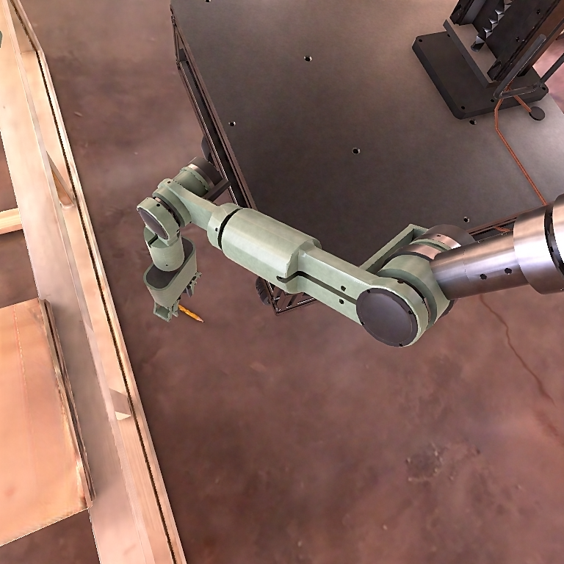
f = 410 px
[request] Let me know whether the light brown wooden board seen at column 72, row 406 is farther from the camera than 200 mm. (yes/no)
[reply] Yes.
[request] Let me check the distance from the light brown wooden board seen at column 72, row 406 to the surface at column 25, row 495.
[reply] I'd say 98 mm.
[request] Which sits in front relative to the camera, the surface at column 39, row 494 or the surface at column 226, row 117?
[reply] That would be the surface at column 39, row 494.
[request] What distance is the surface at column 525, row 123 from the camera at?
[reply] Around 689 mm.
[request] Which has more distance from the camera: the surface at column 25, row 495 or the surface at column 436, row 122?
[reply] The farther one is the surface at column 436, row 122.
[request] Find the depth of the surface at column 533, row 111.
[reply] Depth: 698 mm.
[request] what is distance of the surface at column 483, row 134 to the camera
[reply] 667 mm from the camera.
